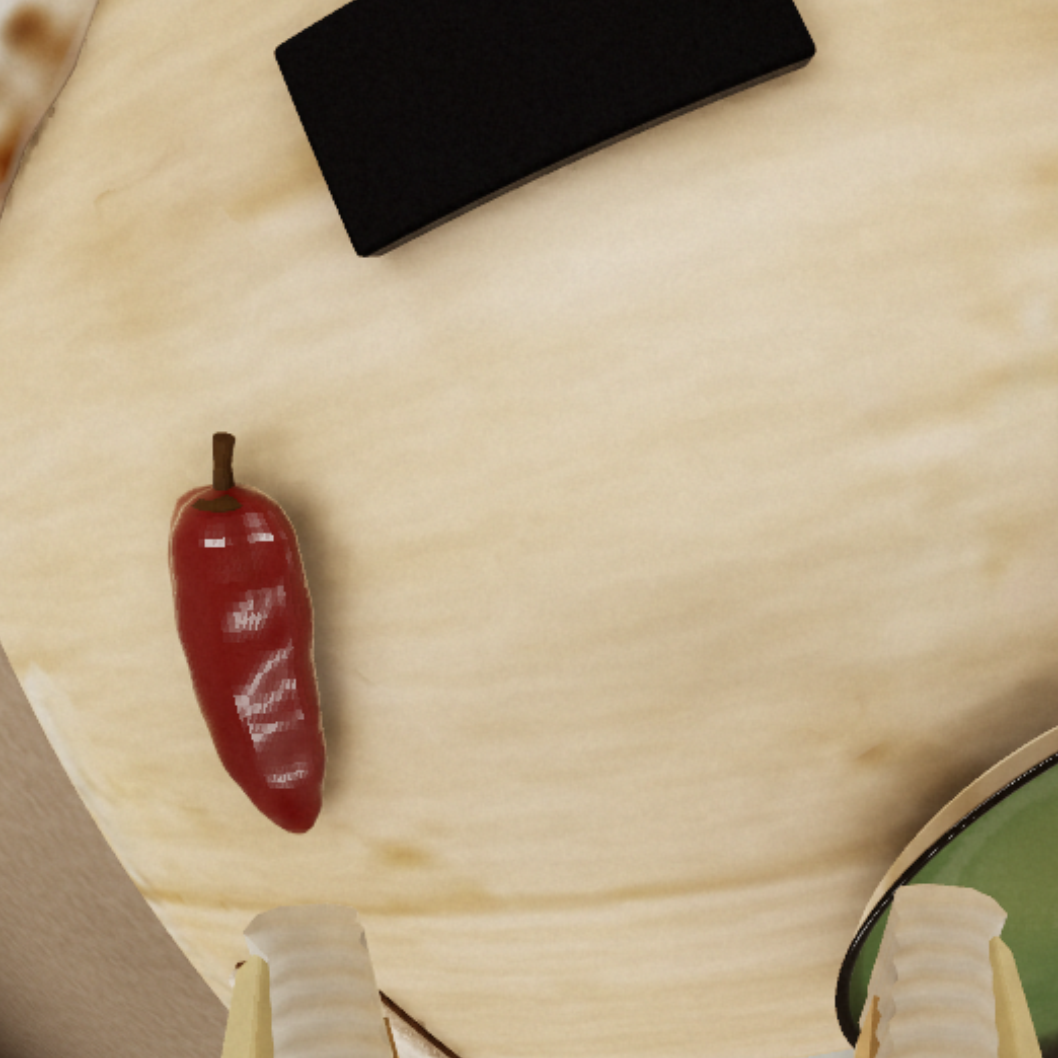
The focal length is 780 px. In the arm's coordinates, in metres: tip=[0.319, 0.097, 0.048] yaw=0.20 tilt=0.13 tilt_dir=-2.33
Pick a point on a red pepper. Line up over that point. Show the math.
Red pepper: at (217, 602)
Spot straight below the gripper: (655, 609)
Gap right in the image ≈ -0.121 m
Gap up in the image ≈ 0.008 m
Image right, in the arm's axes = (cos(yaw), sin(yaw)) = (cos(0.20), sin(0.20)) = (0.980, 0.199)
Image up, in the arm's axes = (-sin(yaw), cos(yaw)) = (-0.199, 0.980)
Move = gap right × image right + gap up × image up = -0.121 × (0.980, 0.199) + 0.008 × (-0.199, 0.980) = (-0.120, -0.016) m
Goal = tip + move = (0.319, 0.097) + (-0.120, -0.016) = (0.199, 0.081) m
Length of the move = √((-0.120)² + (-0.016)²) = 0.121 m
Lined up to begin with (within 0.02 m)? 0.121 ≥ 0.02, so no
